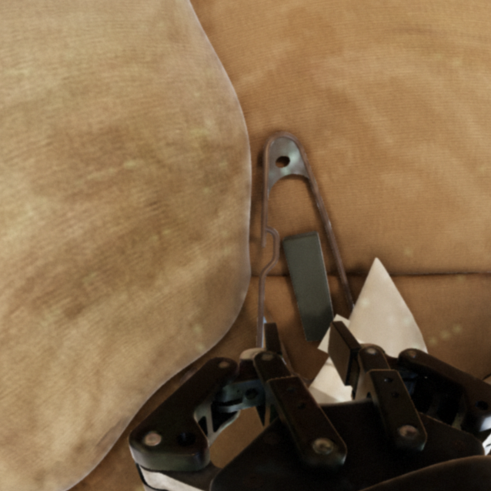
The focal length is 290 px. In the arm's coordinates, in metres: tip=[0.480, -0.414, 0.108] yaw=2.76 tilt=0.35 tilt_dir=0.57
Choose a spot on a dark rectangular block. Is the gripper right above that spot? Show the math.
Dark rectangular block: pixel (305, 252)
Where the gripper would land: (309, 224)
Offset right in the picture ≈ -0.003 m
Offset up in the picture ≈ -0.028 m
Picture right, in the arm's axes = (cos(yaw), sin(yaw)) = (cos(2.76), sin(2.76)) = (-0.928, 0.372)
Picture up, in the arm's axes = (-sin(yaw), cos(yaw)) = (-0.372, -0.928)
Move = offset right · picture right + offset up · picture up = -0.003 · (-0.928, 0.372) + (-0.028) · (-0.372, -0.928) = (0.013, 0.025) m
Goal = tip + move = (0.480, -0.414) + (0.013, 0.025) = (0.493, -0.389) m
Length of the move = √(0.013² + 0.025²) = 0.028 m
Lined up (within 0.02 m)? 0.028 ≥ 0.02, so no
